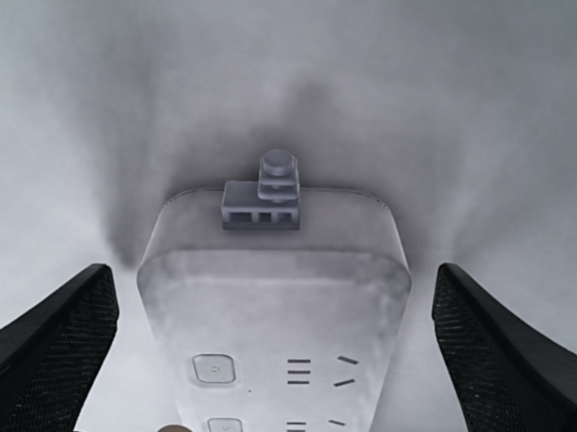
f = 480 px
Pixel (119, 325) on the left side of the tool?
Yes.

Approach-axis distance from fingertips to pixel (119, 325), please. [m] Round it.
It's 0.02m.

